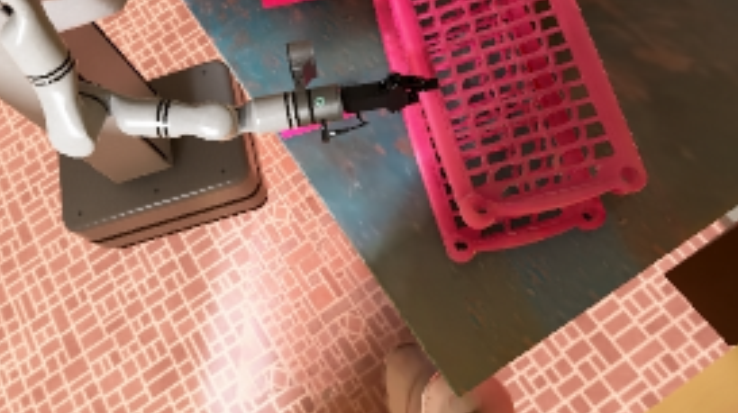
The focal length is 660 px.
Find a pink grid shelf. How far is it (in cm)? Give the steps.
Position in the image: (620, 141)
Opposite edges: (411, 69), (581, 12)
Size in pixels = sqrt((581 - 411)**2 + (69 - 12)**2) = 179 px
Real size ~ 26.0 cm
Depth = focal length * real size / size in pixels = 660 * 26.0 / 179 = 95.9 cm
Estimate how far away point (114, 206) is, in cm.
172.8
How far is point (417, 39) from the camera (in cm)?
101.1
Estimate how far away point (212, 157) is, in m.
1.731
